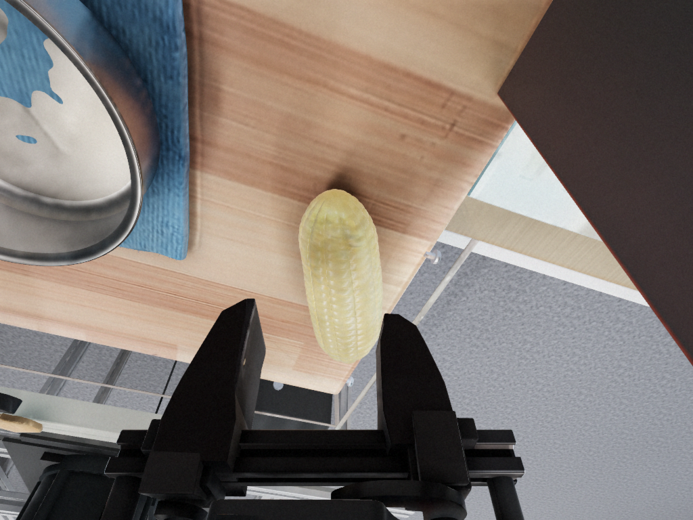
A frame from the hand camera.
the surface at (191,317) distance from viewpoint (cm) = 21
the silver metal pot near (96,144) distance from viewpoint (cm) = 14
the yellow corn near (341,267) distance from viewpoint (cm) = 14
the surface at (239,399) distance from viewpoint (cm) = 10
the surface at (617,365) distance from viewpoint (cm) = 114
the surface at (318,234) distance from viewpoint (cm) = 14
